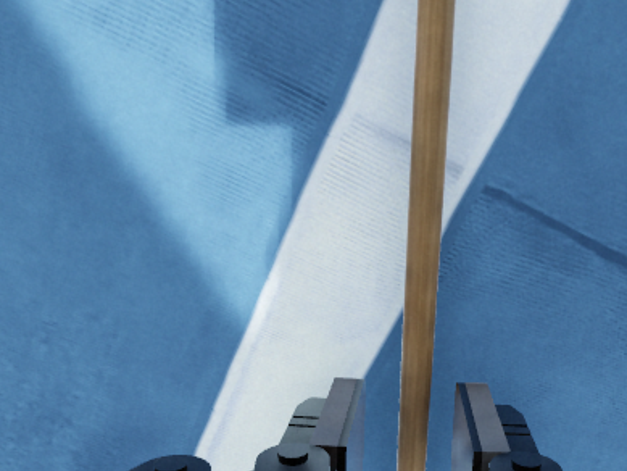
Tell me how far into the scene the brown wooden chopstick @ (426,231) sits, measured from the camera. The brown wooden chopstick @ (426,231) lies at roughly 137 mm from the camera.
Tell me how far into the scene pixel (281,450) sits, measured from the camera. Pixel (281,450) lies at roughly 112 mm from the camera.
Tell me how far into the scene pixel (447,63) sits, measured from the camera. Pixel (447,63) lies at roughly 126 mm from the camera.
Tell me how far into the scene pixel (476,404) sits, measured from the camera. Pixel (476,404) lies at roughly 136 mm from the camera.
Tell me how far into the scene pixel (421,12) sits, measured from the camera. Pixel (421,12) lies at roughly 124 mm from the camera.
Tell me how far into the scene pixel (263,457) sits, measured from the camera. Pixel (263,457) lies at roughly 113 mm from the camera.
